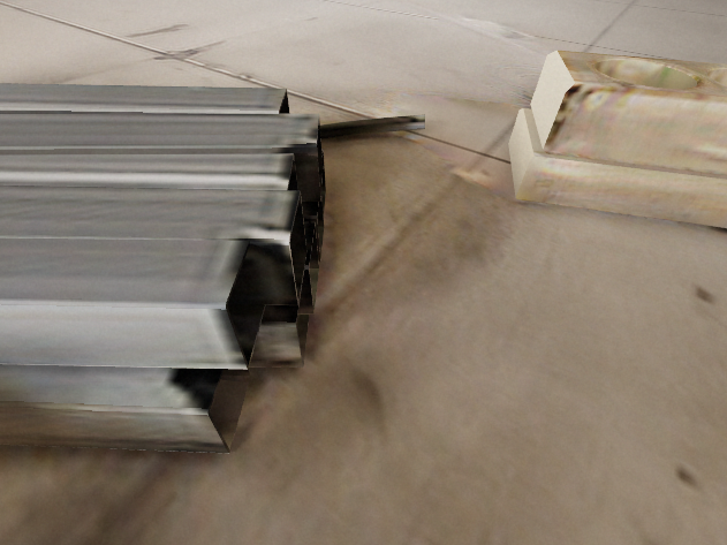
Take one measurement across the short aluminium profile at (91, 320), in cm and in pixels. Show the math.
True size ≈ 2.9 cm
Edge pixels: (91, 366), (93, 238)
Size in the image = √((93 − 91)² + (366 − 238)²) = 128 px
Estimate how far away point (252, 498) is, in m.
0.088
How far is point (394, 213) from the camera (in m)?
0.171
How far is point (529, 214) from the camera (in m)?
0.172
